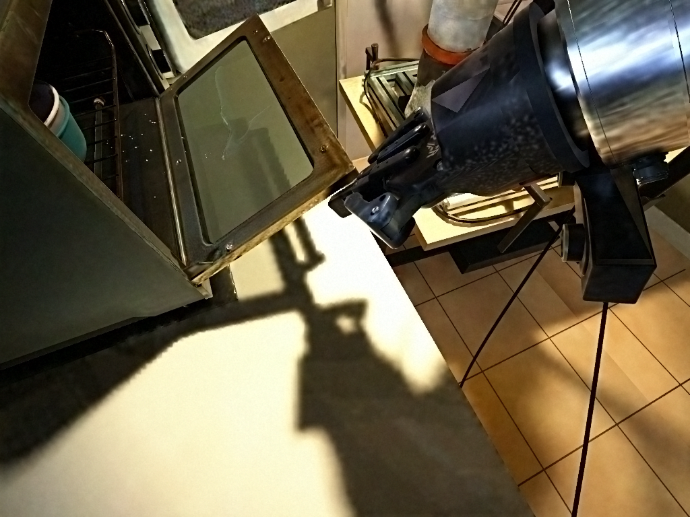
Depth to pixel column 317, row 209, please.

Around 0.413 m.

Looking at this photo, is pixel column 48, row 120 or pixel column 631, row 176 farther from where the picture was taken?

Pixel column 48, row 120 is the farther one.

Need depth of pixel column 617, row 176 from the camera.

It's about 0.141 m away.

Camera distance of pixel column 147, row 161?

Its depth is about 0.354 m.

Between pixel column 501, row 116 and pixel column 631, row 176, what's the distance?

Roughly 0.096 m in a straight line.

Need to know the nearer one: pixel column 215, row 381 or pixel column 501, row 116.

Closer: pixel column 501, row 116

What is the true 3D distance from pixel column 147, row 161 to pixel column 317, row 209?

Close to 0.221 m.

